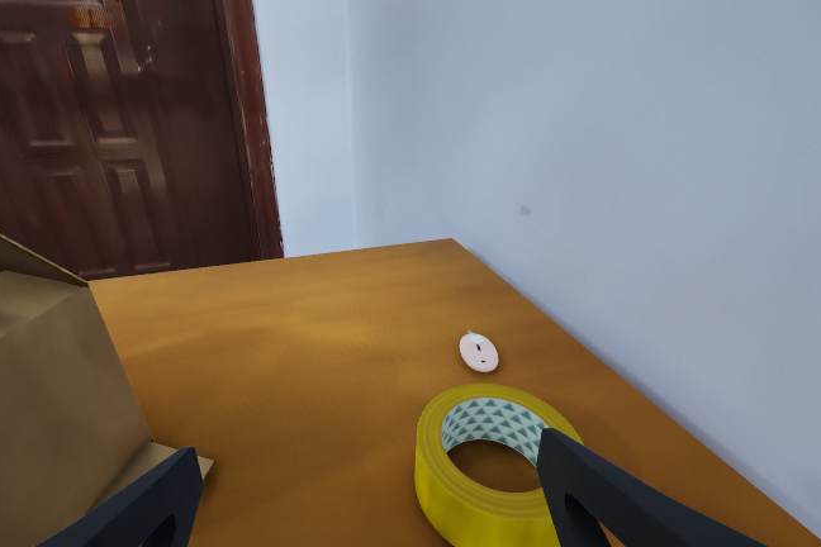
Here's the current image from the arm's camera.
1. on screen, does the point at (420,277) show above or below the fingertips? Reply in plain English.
In the camera image, the point at (420,277) is above the fingertips.
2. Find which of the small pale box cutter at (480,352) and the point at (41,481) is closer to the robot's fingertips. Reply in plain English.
My pick is the point at (41,481).
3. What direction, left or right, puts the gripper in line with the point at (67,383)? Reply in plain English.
My answer: left.
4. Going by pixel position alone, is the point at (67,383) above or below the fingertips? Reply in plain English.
In the picture, the point at (67,383) is above the fingertips.
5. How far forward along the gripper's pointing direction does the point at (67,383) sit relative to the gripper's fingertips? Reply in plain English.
Around 0.119 m forward.
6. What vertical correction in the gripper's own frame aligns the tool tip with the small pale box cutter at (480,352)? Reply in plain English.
Move the gripper 0.138 m down.
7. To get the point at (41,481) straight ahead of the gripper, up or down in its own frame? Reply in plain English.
It's down in the gripper's frame.
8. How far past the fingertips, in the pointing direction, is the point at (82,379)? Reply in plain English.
That'd be 0.127 m.
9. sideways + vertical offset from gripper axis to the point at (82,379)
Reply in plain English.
The gripper should go 0.171 m left and 0.064 m down.
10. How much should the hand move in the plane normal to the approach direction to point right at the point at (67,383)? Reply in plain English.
Move 0.173 m left and 0.060 m down.
